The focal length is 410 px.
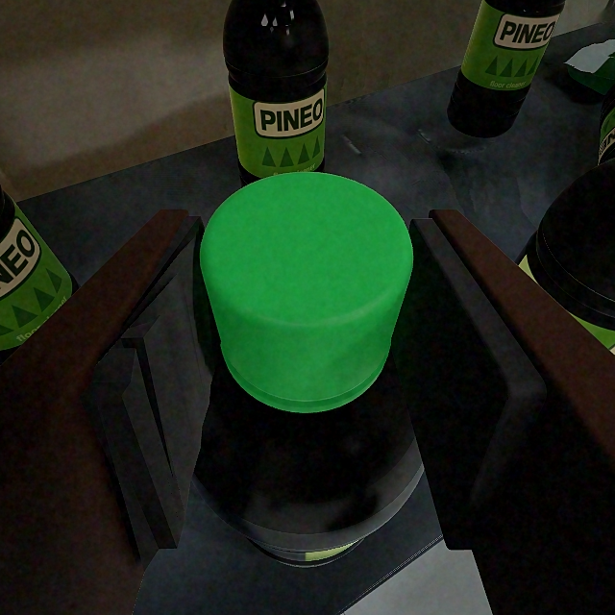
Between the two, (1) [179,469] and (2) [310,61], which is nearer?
(1) [179,469]

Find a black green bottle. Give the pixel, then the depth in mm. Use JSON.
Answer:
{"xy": [505, 78], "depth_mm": 365}

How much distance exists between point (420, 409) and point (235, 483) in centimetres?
4.2

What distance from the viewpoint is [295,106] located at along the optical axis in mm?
256

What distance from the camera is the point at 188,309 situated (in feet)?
0.172

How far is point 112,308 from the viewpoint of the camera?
39 millimetres

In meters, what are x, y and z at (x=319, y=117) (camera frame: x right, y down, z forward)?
(0.008, -0.127, 0.276)

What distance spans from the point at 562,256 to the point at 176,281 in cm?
16.0

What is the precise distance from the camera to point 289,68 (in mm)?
236

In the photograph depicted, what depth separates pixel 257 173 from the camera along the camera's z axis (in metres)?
0.300

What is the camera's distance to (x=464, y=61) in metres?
0.386

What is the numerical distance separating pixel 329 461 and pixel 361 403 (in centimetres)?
1.2

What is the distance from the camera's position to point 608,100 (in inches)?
15.31

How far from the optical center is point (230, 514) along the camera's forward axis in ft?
0.280

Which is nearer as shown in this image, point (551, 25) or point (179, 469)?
point (179, 469)

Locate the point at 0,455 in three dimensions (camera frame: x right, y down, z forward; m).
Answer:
(-0.019, 0.009, 0.025)

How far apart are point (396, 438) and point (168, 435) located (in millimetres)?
50

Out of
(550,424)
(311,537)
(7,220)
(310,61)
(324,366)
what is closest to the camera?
(550,424)
